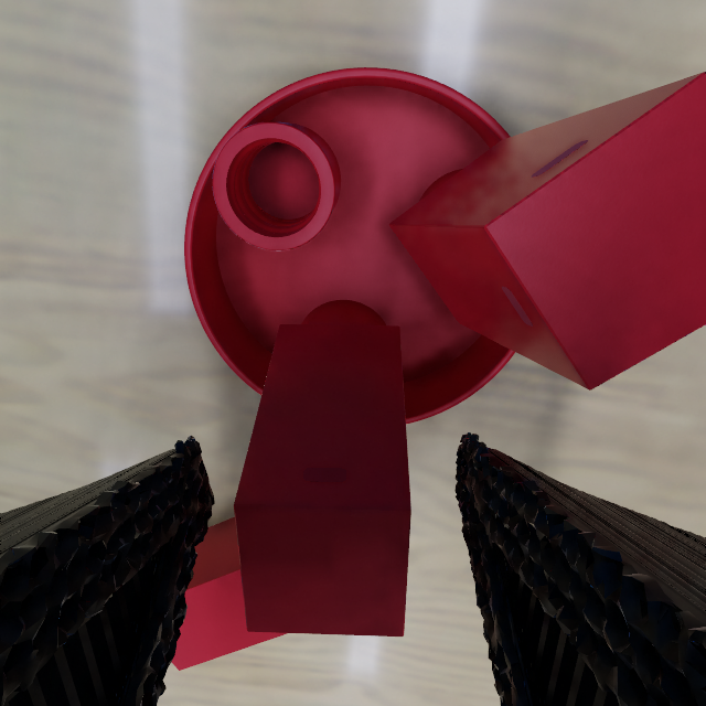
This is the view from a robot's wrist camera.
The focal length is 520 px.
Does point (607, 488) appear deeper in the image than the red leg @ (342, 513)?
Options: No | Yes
Yes
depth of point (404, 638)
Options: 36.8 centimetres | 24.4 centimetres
24.4 centimetres
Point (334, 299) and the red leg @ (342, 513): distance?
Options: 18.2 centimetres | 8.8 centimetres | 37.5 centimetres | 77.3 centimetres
8.8 centimetres
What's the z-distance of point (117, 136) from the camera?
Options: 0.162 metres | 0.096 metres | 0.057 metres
0.162 metres
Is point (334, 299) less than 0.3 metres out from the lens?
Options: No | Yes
Yes
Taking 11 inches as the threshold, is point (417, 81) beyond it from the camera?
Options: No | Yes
No
